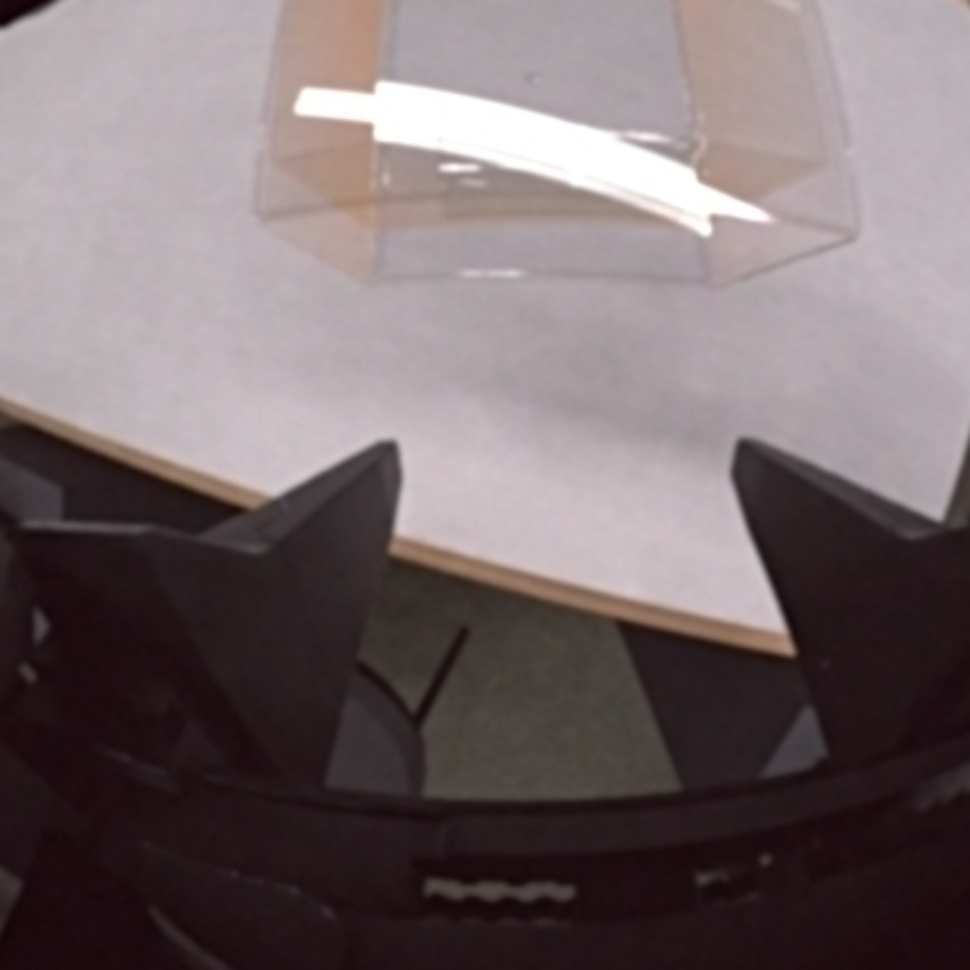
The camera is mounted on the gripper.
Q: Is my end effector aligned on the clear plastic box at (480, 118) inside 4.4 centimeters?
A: No.
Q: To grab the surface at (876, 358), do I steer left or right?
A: right
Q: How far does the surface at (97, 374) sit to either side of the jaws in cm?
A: left 24.4
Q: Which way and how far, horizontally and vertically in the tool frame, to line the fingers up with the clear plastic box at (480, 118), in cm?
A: left 2.1, then up 7.6
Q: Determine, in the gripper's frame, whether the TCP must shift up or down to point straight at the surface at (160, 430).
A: down
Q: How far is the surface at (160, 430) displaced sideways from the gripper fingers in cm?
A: left 19.7
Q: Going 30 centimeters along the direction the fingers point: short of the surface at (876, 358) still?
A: No.
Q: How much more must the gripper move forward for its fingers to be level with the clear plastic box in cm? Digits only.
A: 2.9
